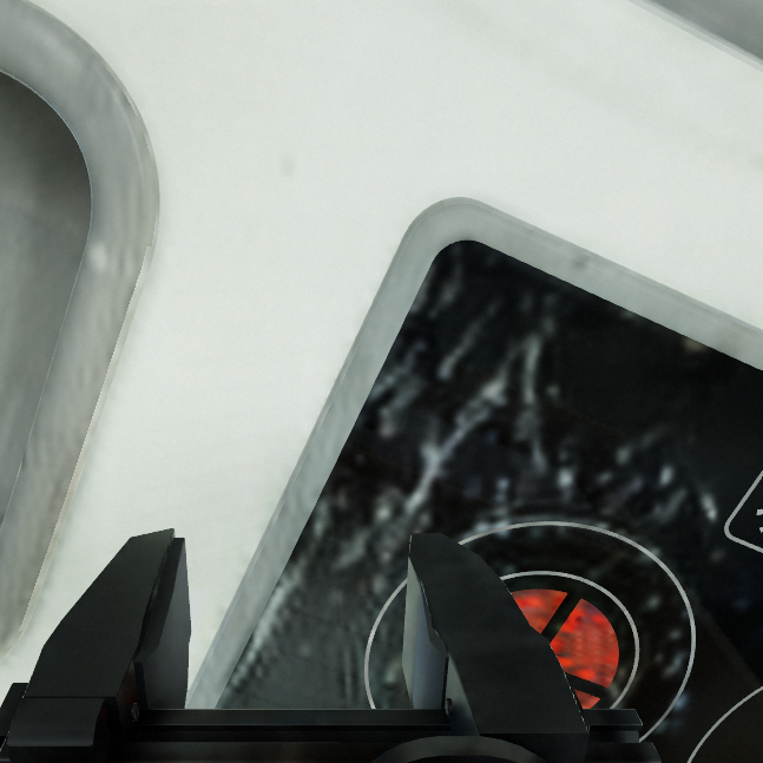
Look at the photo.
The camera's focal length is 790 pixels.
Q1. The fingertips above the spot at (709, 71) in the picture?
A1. no

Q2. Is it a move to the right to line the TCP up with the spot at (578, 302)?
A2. yes

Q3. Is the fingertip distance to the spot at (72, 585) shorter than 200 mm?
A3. yes

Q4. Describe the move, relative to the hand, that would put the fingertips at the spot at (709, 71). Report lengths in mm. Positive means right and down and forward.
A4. +85, -88, +55

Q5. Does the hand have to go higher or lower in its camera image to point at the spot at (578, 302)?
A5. up

